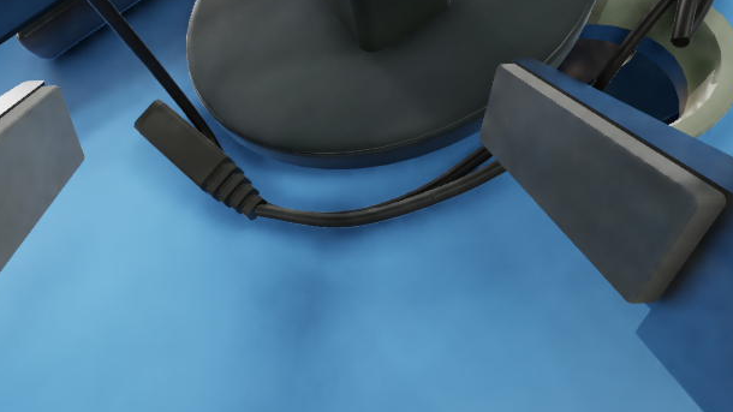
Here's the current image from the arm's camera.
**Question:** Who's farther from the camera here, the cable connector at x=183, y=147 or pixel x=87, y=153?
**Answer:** Between the cable connector at x=183, y=147 and pixel x=87, y=153, the greater distance from the camera belongs to pixel x=87, y=153.

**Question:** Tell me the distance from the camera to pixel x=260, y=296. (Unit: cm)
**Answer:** The camera sees pixel x=260, y=296 at a depth of 14.2 cm.

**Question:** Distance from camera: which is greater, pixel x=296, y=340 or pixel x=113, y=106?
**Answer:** From the camera's viewpoint, the farther of pixel x=296, y=340 and pixel x=113, y=106 is pixel x=113, y=106.

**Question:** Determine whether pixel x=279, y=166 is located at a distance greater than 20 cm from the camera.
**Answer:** Nope.

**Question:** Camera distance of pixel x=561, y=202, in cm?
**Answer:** The scene depth at pixel x=561, y=202 is 7.5 cm.

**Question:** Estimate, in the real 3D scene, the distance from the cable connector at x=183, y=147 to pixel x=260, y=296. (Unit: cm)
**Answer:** In the real scene, the cable connector at x=183, y=147 and pixel x=260, y=296 are separated by 6.2 cm, point to point.

